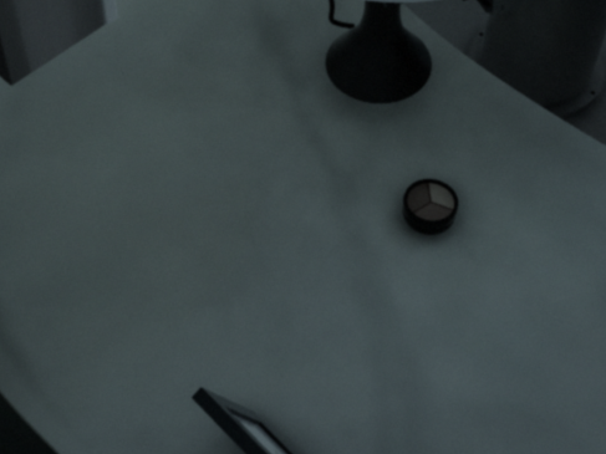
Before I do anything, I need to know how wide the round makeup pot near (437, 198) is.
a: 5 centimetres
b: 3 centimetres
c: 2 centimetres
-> a
